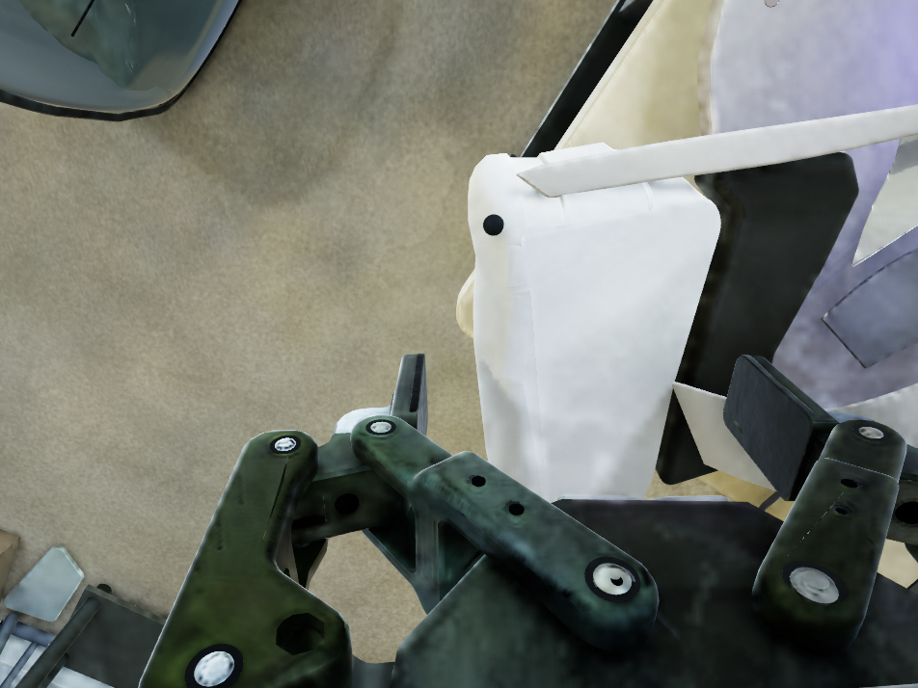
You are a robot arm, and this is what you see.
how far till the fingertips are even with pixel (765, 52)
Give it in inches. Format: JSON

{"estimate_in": 3.2}

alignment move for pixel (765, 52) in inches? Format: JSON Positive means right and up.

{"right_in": 3.1, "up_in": 3.6}

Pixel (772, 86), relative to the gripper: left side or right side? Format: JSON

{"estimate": "right"}

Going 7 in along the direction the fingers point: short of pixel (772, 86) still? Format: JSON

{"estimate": false}

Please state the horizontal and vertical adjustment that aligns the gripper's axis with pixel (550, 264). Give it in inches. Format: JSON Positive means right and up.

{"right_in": -0.2, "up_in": 1.2}

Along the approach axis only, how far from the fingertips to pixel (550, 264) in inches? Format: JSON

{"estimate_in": 0.4}

